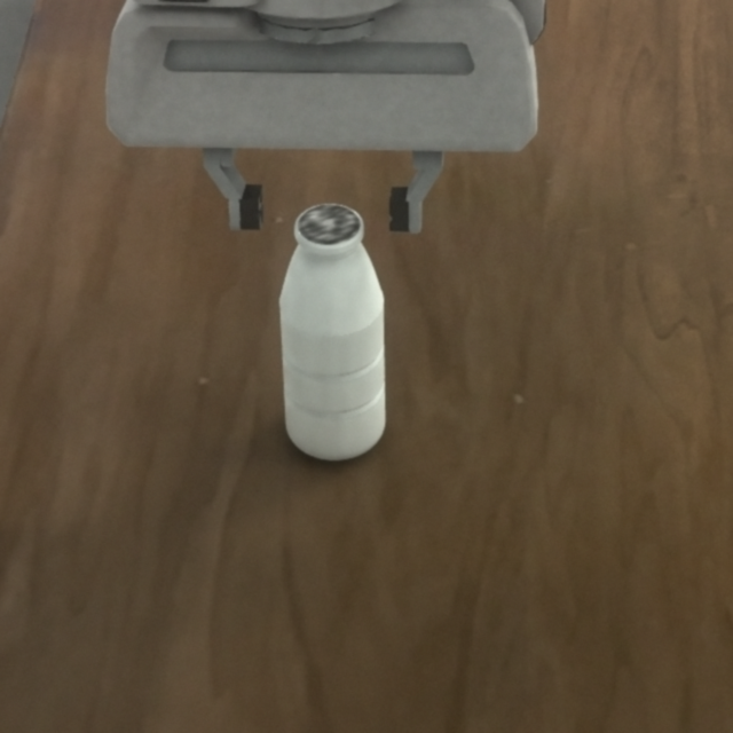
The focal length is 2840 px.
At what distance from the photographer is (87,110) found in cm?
165.6

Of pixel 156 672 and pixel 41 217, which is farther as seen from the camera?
pixel 41 217

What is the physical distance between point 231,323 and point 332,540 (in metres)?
0.169

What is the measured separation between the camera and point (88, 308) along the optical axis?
5.013 feet

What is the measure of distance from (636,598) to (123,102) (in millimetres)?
340

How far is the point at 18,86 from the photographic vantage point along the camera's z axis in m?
1.674

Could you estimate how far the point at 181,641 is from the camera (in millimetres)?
1352

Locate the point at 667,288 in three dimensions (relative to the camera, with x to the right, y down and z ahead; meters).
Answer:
(0.162, -0.042, 1.533)

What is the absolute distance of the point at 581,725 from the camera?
1.310 metres

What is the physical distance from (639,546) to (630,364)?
0.430ft

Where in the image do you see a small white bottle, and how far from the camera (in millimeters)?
[320,270], 1362 millimeters

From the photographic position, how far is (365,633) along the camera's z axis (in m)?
1.354

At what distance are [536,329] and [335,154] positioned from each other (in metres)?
0.186

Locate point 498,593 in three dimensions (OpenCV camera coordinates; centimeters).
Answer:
(6.4, 11.0, 137.1)

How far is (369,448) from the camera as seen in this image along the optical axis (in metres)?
1.439

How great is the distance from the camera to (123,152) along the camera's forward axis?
162.6cm

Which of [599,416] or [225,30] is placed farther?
[599,416]

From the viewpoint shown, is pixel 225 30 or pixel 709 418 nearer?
pixel 225 30
